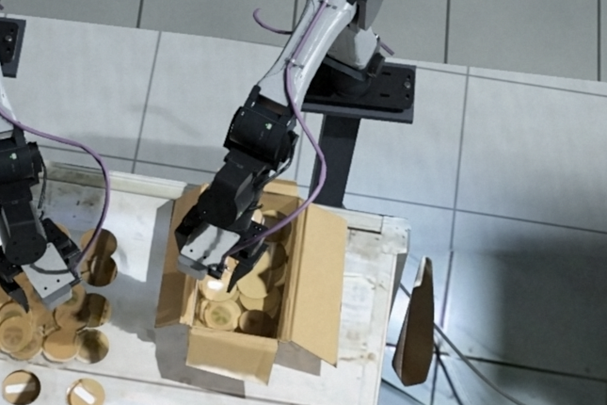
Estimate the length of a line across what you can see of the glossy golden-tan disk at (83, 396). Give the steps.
Real size ≈ 5.5 cm
Opposite edges: (65, 396), (105, 396)
Apparent size = 105 − 65 = 40 px
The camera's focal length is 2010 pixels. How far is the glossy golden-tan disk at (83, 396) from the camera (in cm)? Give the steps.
Depth = focal length × real size ÷ apparent size = 2010 × 5.5 ÷ 40 = 276.4 cm
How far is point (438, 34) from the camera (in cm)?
392.3
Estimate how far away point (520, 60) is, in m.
3.90
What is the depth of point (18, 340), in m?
2.86
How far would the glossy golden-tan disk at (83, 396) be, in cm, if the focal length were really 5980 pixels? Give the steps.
Depth = focal length × real size ÷ apparent size = 5980 × 5.5 ÷ 40 = 822.2 cm
